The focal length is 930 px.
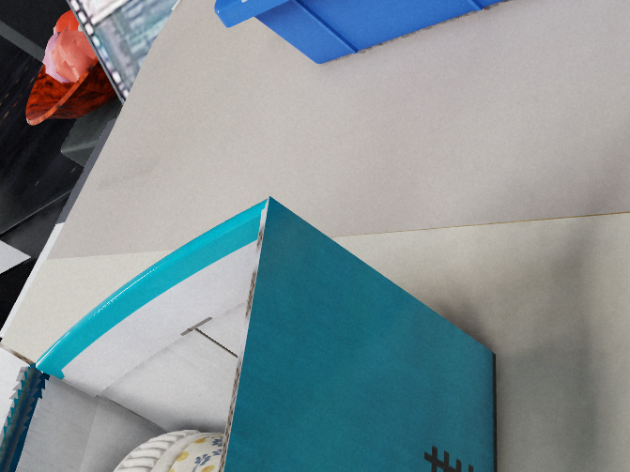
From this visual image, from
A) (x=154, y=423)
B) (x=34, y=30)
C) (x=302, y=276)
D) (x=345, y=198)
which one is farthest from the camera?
(x=34, y=30)

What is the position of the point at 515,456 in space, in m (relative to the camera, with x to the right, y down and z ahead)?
(0.059, 0.065, 0.269)

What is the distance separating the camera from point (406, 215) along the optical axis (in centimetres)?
37.9

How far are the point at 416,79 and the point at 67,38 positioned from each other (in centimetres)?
106.7

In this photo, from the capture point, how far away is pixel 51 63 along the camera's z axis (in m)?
1.45

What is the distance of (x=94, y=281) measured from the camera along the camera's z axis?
61.1 cm

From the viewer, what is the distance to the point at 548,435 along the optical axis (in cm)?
26.4

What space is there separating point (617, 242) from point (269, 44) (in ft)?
1.17

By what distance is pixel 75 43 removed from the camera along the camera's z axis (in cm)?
138.2

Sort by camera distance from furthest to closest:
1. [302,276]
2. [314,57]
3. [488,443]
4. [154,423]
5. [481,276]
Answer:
1. [314,57]
2. [154,423]
3. [481,276]
4. [488,443]
5. [302,276]

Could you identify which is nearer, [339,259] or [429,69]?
[339,259]

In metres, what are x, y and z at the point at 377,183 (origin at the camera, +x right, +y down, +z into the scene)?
(0.028, -0.023, 0.408)

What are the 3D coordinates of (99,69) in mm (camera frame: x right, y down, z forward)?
(-308, -238, 1362)

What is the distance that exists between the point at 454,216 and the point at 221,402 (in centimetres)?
11.1

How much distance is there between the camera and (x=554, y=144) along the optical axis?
330 mm

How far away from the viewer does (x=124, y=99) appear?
1.18 metres

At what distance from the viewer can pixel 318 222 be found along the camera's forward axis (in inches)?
16.95

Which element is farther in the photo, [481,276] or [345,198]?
[345,198]

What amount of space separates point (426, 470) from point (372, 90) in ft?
0.81

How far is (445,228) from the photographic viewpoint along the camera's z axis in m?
0.35

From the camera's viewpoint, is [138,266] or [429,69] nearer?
[429,69]

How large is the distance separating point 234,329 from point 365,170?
14.7 centimetres

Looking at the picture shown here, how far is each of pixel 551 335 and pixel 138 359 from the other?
0.451 ft
